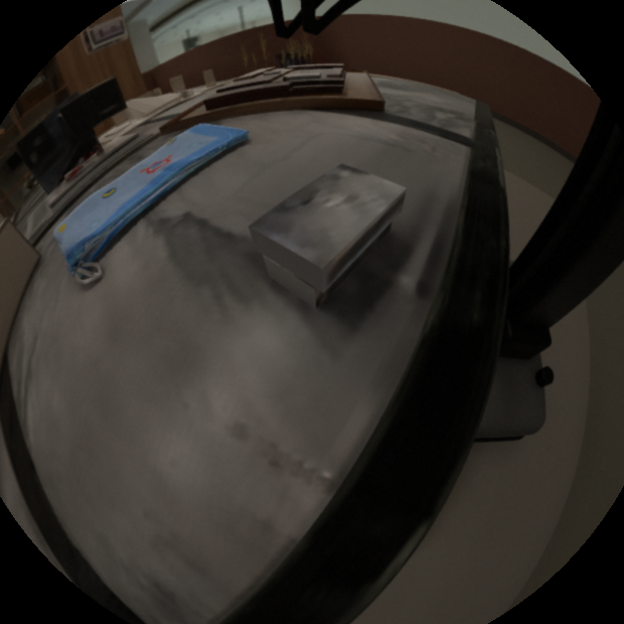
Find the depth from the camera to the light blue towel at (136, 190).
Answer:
7.8 in.
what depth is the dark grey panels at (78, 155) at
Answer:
14.1 in.
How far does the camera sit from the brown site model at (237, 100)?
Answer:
14.1 in.
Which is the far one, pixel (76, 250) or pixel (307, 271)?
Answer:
Pixel (76, 250).
